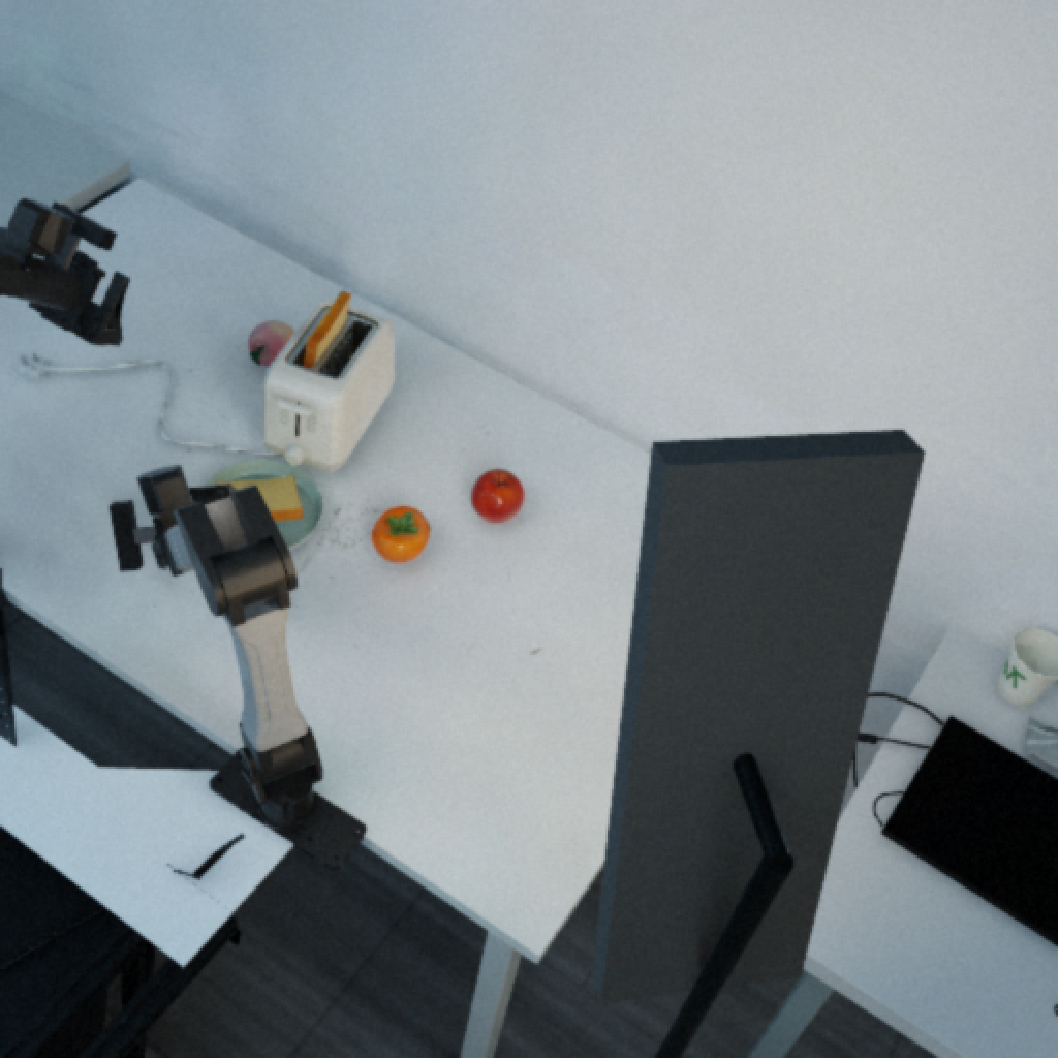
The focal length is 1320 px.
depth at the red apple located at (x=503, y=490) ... 6 feet.
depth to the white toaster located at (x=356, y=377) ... 6 feet.
